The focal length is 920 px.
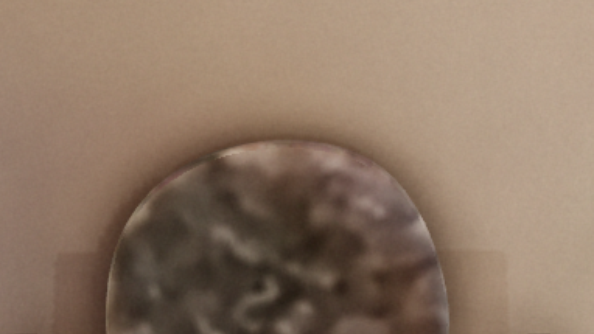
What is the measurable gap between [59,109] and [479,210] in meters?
0.079

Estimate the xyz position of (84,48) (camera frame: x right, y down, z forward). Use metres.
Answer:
(-0.038, -0.021, 0.164)

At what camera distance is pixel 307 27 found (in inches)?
6.44

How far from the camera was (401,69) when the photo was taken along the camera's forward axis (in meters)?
0.165

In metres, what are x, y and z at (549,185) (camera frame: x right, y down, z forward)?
(0.047, 0.003, 0.169)

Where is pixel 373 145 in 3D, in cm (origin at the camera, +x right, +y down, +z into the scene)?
(1.4, -0.4, 16.7)

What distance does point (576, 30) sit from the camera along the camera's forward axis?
0.539 feet

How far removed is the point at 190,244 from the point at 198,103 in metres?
0.026

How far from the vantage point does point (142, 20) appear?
16.3 cm

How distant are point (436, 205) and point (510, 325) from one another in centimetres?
2.7

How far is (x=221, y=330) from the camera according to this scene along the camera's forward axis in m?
0.164

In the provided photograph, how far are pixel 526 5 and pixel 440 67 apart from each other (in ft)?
0.061

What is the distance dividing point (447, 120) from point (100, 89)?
0.207 feet

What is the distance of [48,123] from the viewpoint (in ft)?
0.544

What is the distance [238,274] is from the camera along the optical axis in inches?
6.38

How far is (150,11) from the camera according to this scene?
163mm

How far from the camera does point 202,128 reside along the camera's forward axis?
0.166 m
